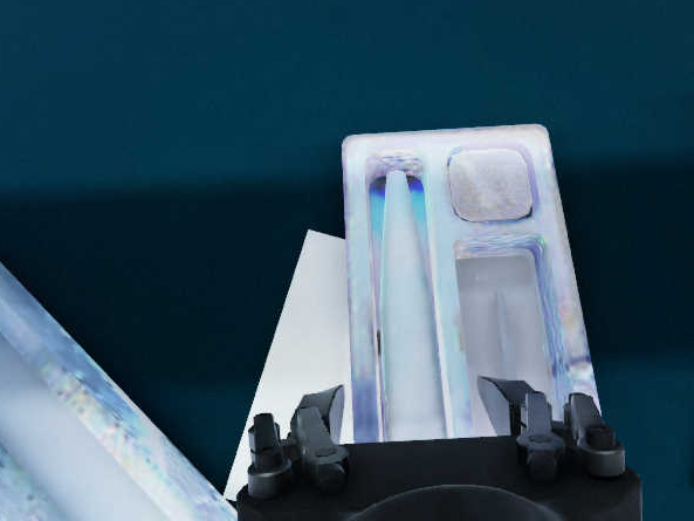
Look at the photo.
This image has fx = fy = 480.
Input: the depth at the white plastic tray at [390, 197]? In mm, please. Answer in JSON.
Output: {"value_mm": 248}
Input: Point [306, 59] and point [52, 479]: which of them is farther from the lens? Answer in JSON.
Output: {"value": "point [306, 59]"}
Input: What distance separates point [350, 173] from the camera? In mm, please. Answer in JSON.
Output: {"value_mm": 246}
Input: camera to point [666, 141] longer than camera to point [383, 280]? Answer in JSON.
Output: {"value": true}
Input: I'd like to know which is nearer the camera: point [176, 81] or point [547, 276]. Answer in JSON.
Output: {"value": "point [547, 276]"}
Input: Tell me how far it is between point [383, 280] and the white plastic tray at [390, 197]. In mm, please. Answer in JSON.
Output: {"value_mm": 45}
